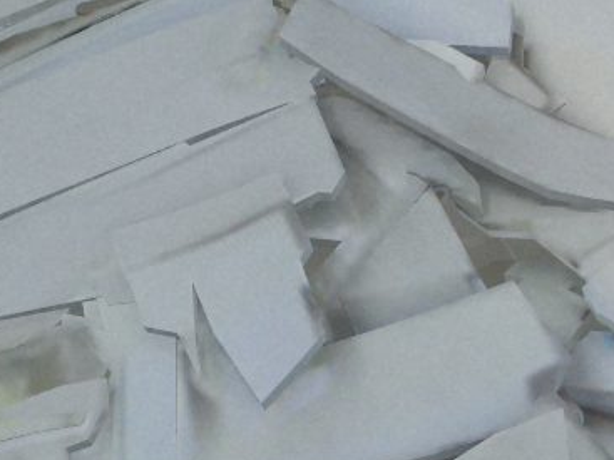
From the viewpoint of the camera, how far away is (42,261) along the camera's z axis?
19.9cm

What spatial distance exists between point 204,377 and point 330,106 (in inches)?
3.04

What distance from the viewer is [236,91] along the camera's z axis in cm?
21.1

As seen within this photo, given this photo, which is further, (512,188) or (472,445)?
(512,188)

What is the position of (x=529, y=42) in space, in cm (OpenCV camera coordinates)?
(6.2, -5.2, 23.2)

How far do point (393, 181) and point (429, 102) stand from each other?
0.023m

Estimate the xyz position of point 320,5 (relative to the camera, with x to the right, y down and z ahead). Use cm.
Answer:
(0.4, -6.0, 22.0)

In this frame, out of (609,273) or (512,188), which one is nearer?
(609,273)

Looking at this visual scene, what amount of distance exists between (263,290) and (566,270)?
0.085 m

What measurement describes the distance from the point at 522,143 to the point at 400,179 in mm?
33

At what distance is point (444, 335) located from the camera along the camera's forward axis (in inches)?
7.02

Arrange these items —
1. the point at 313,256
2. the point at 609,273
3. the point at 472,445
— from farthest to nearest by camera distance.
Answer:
the point at 313,256, the point at 609,273, the point at 472,445

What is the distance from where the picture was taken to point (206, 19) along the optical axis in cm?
22.8

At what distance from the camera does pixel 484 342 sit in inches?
6.89

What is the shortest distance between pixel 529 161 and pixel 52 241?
4.72 inches

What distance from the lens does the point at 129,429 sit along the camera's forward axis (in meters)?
0.178

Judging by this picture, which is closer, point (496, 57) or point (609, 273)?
point (609, 273)

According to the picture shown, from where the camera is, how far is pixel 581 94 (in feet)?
0.729

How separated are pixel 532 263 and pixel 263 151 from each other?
3.12 inches

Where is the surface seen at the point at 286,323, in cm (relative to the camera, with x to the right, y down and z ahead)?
(-0.4, 2.1, 17.9)

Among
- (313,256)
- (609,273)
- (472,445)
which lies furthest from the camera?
(313,256)

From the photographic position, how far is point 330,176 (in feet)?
0.634

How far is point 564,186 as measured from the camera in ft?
0.665
